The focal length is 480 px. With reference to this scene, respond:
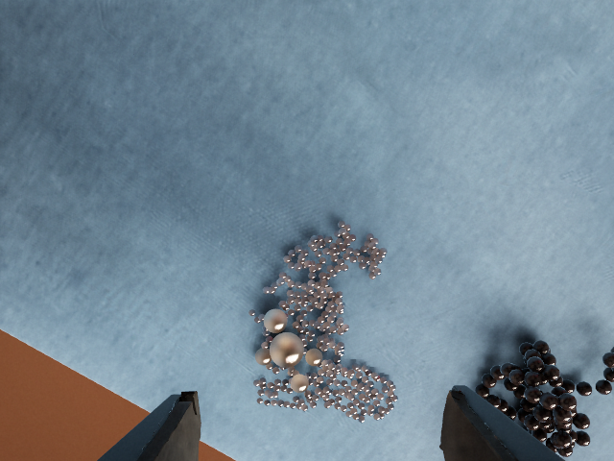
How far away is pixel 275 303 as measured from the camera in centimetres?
11.8

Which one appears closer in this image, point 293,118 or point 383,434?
point 293,118

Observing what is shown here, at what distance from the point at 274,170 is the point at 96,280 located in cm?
5.1

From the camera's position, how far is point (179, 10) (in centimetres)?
10.1

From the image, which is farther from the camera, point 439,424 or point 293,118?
point 439,424

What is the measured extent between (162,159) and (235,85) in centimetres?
2.4

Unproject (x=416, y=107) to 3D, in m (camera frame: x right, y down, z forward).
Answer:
(0.025, -0.028, 0.108)

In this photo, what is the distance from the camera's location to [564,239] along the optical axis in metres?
0.12

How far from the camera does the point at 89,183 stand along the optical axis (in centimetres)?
11.0

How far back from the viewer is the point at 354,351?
122mm

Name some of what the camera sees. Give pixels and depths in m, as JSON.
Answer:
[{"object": "black bead necklace", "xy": [558, 416], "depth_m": 0.106}, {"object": "beaded necklace", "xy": [284, 351], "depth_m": 0.115}]

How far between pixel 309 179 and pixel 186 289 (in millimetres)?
40

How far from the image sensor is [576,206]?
0.12 m

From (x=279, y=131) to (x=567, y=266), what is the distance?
0.256 feet

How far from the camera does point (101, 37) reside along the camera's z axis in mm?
102

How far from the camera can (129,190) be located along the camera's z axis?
110 mm

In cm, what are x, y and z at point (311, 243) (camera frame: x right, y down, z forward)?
(0.1, 0.3, 11.2)
